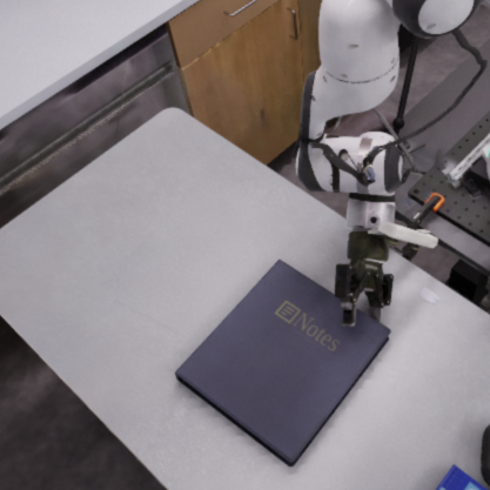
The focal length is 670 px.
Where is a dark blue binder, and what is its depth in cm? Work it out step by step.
Position in the image: (283, 327)
Opposite edges: (232, 421), (330, 291)
Apparent size = √((330 - 232)² + (421 - 291)²) = 163 px
Physical size ≈ 29.6 cm
Distance = focal length · physical size / apparent size = 670 · 29.6 / 163 = 121.7 cm
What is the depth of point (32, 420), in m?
1.97
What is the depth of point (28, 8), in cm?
168.4
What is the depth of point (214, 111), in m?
2.00
